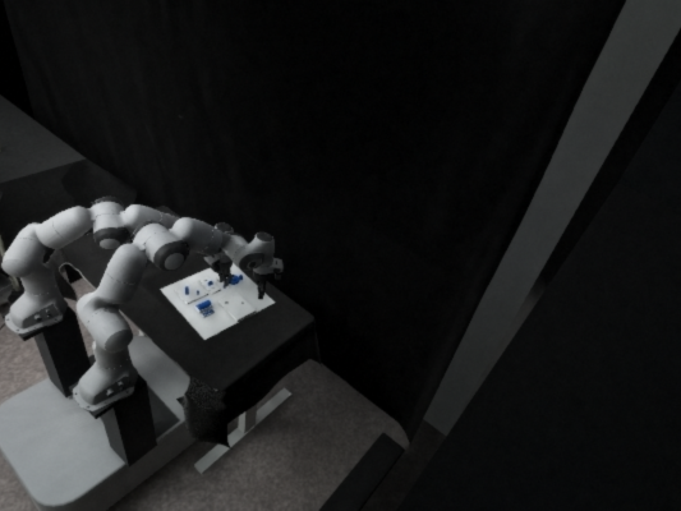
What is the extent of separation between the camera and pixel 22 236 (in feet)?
5.95

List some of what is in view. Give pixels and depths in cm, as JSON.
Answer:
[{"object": "white task board", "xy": [235, 307], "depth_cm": 221.9}]

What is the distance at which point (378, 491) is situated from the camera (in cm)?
247.0

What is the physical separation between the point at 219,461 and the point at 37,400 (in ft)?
2.98

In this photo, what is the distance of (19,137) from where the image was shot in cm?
311.1

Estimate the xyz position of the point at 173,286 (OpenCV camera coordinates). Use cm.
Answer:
(-79.8, 15.0, 227.6)

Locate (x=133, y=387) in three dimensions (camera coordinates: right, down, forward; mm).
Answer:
(-788, 504, 1823)

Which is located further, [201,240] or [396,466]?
[396,466]

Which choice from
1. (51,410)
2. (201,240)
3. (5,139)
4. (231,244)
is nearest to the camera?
(201,240)

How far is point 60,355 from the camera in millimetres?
2144

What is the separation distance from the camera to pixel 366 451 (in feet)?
8.62

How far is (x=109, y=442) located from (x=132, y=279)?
1.02m

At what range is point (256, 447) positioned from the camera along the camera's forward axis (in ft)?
8.38

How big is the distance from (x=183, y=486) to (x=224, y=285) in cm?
102.0

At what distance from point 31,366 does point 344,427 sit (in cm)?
180.8

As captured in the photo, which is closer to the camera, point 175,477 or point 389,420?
point 175,477

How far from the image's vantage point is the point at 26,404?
225.6 cm

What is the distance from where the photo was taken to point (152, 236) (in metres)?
1.57
